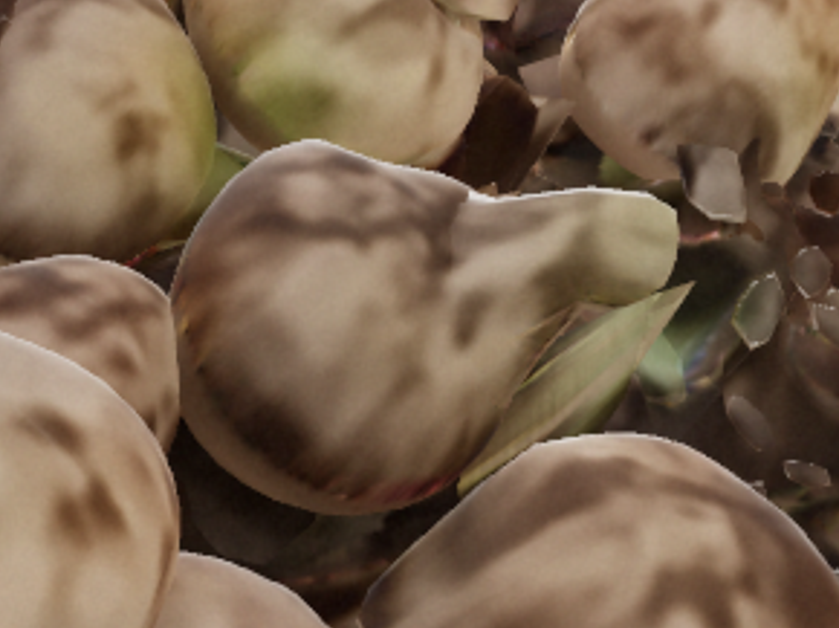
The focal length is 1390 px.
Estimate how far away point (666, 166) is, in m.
0.24
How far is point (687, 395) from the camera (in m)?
0.24
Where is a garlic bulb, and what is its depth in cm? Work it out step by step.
Location: (348, 282)
Edge pixels: (383, 511), (439, 174)
Apparent size = √((439 − 383)² + (511 − 174)²) = 342 px
Real size ≈ 4.4 cm
Distance = focal length × real size / apparent size = 1390 × 4.4 / 342 = 17.9 cm
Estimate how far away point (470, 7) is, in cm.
21.2
